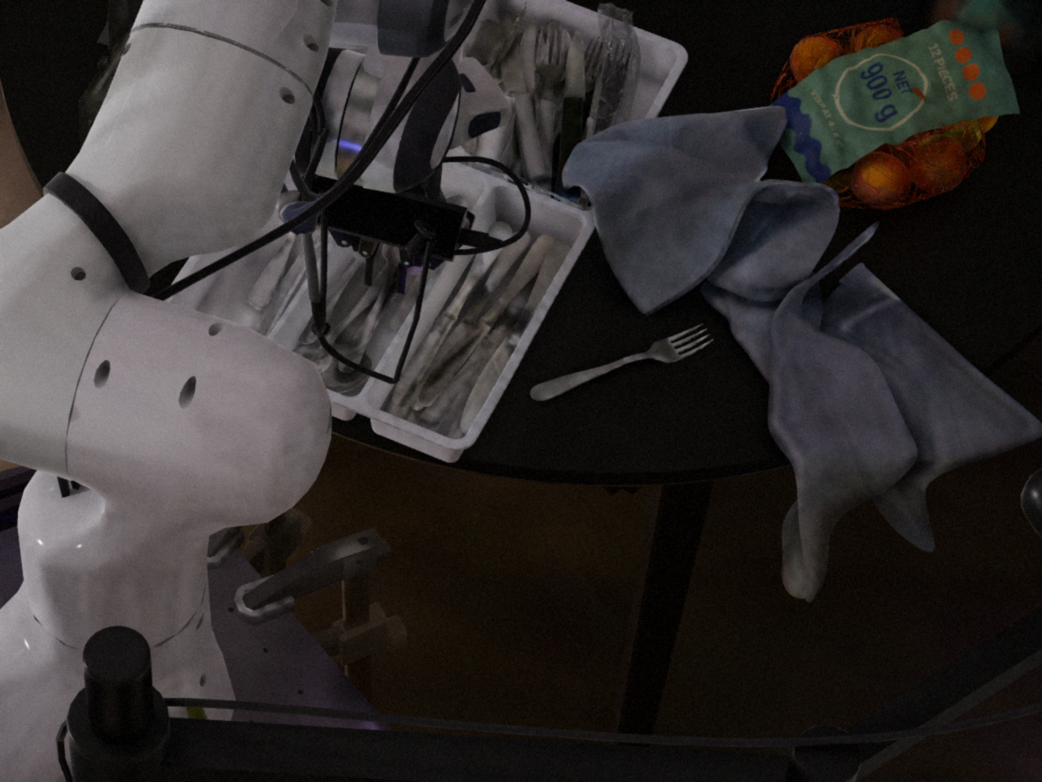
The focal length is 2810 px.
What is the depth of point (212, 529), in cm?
155.4
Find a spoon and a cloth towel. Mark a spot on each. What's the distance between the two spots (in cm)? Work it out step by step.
Spoon: at (367, 327), depth ≈ 234.3 cm
Cloth towel: at (686, 208), depth ≈ 237.7 cm
Offset across the image ≈ 28.7 cm
Depth offset = 237.7 − 234.3 = 3.4 cm
Straight-line distance = √(offset across the image² + depth offset²) = √(28.7² + 3.4²) = 28.9 cm
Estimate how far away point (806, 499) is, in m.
2.311
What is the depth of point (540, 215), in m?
2.417
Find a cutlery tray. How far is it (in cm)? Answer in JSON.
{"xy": [566, 228], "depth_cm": 241.5}
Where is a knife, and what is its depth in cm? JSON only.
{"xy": [427, 396], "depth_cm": 230.1}
